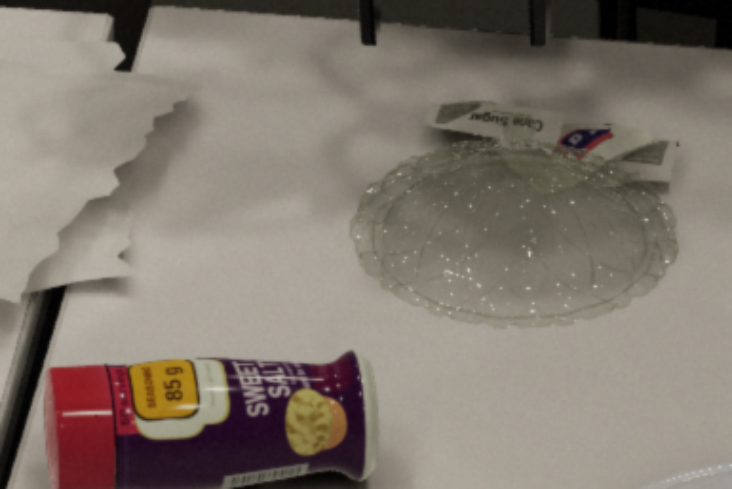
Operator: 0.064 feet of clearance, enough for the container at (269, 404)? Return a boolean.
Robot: False
